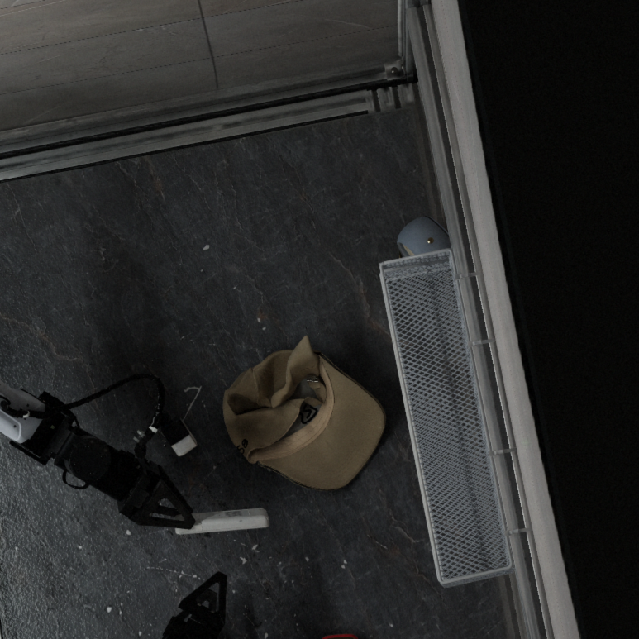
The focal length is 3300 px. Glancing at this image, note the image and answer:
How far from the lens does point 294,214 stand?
478.0cm

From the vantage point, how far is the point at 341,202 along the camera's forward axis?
15.684ft

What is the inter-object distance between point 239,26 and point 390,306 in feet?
1.415

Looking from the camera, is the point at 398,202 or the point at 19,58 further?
the point at 398,202

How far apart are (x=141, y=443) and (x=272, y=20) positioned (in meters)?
0.607

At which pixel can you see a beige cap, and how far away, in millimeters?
(286,441), 4718 millimeters

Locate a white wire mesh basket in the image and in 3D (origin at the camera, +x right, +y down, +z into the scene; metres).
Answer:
(436, 546), at (0.156, 0.305, 4.423)

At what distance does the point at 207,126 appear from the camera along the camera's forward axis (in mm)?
4817

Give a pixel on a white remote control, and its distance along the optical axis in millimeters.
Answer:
(217,523), 4577 millimeters

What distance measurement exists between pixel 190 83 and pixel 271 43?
0.206 meters

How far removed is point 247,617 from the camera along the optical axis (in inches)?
185.32

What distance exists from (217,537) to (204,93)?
0.657 meters

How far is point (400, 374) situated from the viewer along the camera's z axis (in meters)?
4.332

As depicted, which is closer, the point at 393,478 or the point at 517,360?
the point at 517,360

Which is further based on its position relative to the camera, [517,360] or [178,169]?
[178,169]

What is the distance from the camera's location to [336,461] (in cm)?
471.9

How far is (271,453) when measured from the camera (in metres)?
4.701

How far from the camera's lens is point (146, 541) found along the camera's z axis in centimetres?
472.3

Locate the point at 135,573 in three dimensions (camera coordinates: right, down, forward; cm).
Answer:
(-26.4, 36.3, 471.8)

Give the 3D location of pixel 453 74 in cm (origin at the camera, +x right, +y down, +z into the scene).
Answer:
(16.6, -30.4, 410.2)
